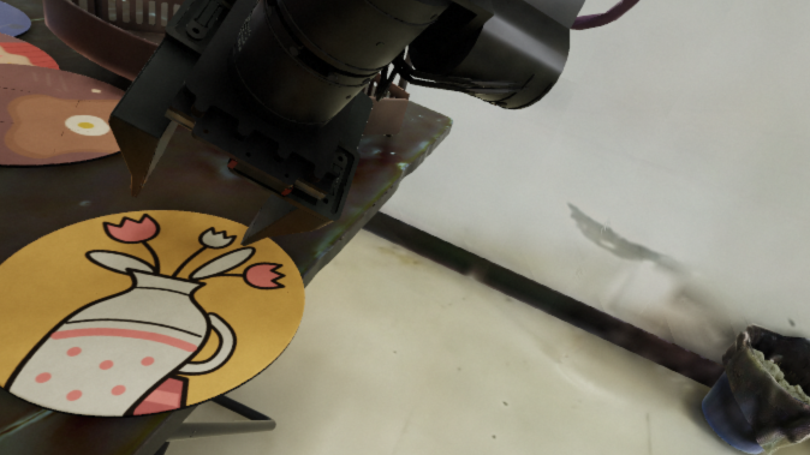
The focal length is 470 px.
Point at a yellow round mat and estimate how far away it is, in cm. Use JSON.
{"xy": [111, 352], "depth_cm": 23.2}
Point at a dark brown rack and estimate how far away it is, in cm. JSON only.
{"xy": [72, 24], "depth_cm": 40.8}
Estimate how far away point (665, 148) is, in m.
1.20
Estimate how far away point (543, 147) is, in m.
1.29
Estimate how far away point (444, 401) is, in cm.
113.0
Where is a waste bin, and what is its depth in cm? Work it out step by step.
Location: (794, 379)
Endpoints: (752, 453), (803, 337)
Span in the image = sqrt((803 - 752)^2 + (453 - 337)^2) = 127 px
True span ≈ 35.2 cm
Depth = focal length * true span / span in the image = 470 * 35.2 / 127 = 130.3 cm
